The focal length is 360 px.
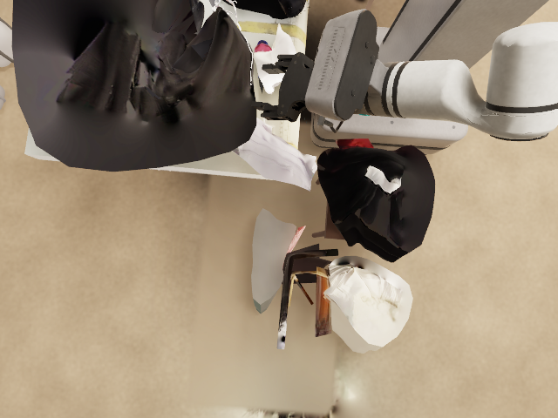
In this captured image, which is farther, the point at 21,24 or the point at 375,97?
the point at 21,24

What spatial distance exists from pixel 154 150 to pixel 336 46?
360 mm

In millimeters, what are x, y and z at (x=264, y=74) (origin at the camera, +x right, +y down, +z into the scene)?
(-28, -266, 708)

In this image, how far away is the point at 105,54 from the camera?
57.2cm

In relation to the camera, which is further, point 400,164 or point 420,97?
point 400,164

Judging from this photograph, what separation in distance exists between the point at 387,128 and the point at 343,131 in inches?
5.95

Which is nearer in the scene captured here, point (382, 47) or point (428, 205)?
point (428, 205)

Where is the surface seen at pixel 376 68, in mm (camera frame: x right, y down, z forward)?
(96, -139, 354)

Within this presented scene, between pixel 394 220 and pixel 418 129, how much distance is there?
43.9 cm

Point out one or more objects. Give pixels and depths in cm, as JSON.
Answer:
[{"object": "black garments", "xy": [370, 208], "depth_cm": 94.0}]

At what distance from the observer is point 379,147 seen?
1.378 m

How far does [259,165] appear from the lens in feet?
2.188

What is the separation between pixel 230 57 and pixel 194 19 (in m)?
0.178

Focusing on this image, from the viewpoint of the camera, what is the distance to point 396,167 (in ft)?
2.991

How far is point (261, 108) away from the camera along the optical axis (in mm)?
521

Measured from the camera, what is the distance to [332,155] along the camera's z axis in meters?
1.050

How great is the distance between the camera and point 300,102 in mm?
484

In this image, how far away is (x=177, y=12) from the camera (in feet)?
1.954
